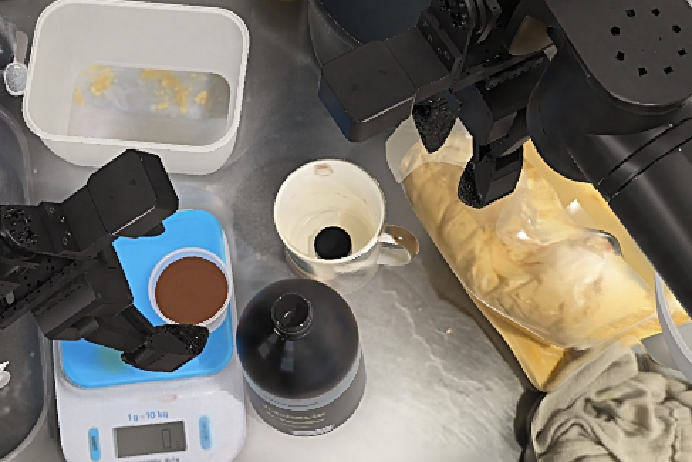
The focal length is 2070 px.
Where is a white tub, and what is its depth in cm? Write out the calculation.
Location: (100, 68)
Opposite edges: (27, 77), (242, 94)
Size in the image = sqrt((242 - 27)^2 + (94 - 77)^2) = 216 px
Actual size ≈ 18.6 cm
Depth = focal length * actual size / size in the image = 2070 * 18.6 / 216 = 178.2 cm
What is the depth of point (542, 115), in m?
1.218
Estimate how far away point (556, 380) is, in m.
1.602
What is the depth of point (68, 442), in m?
1.627
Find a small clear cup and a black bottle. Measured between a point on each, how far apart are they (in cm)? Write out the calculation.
Small clear cup: pixel (179, 276), depth ≈ 161.4 cm
Black bottle: pixel (286, 366), depth ≈ 149.7 cm
Offset across the image ≈ 9.8 cm
Depth offset = 161.4 - 149.7 = 11.7 cm
Total distance = sqrt(offset across the image^2 + depth offset^2) = sqrt(9.8^2 + 11.7^2) = 15.3 cm
